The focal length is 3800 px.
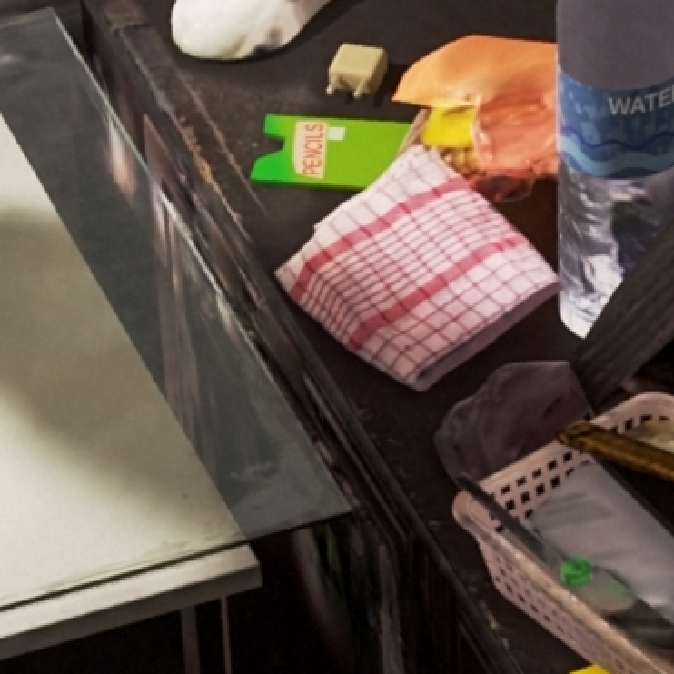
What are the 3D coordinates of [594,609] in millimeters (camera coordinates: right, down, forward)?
(140, 148, 2066)

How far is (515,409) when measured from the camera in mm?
2198

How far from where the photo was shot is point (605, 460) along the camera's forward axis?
6.970 feet

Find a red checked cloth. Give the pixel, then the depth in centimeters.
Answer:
[420,229], 234.3 centimeters

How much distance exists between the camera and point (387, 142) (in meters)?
2.474

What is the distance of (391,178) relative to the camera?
7.797ft

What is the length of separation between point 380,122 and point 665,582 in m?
0.533

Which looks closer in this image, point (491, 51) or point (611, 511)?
point (611, 511)

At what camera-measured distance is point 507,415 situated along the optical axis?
7.212 ft

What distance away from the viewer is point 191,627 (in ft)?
7.553

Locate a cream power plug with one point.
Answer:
(366,71)

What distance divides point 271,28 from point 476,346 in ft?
1.224

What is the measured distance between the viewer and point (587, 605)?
2069 millimetres

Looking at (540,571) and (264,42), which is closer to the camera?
(540,571)

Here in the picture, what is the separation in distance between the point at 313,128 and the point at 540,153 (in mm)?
227

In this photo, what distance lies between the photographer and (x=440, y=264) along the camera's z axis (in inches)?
91.36

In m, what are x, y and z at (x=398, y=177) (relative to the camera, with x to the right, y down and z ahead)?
(0.039, -0.100, 2.375)

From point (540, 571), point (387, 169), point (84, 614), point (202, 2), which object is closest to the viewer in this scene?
point (540, 571)

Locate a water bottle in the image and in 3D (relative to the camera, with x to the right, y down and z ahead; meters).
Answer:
(644, 97), at (0.177, -0.139, 2.197)

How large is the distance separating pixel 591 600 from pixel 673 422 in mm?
143
